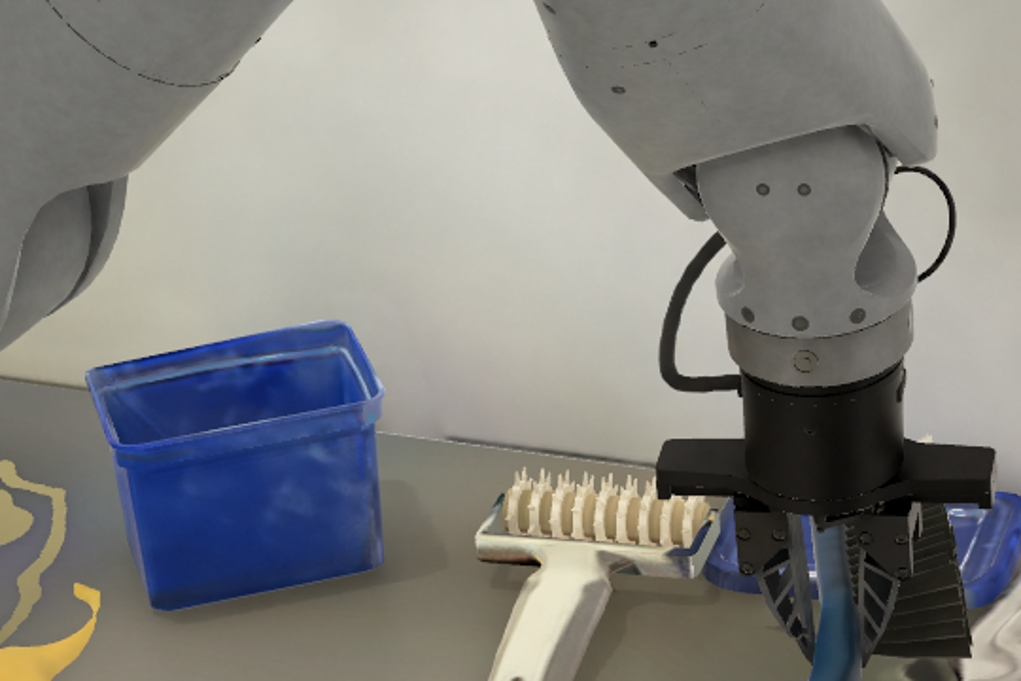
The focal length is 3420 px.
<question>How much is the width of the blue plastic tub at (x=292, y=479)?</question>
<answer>0.13 metres</answer>
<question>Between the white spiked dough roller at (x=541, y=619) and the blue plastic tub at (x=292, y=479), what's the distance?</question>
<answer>0.16 metres</answer>
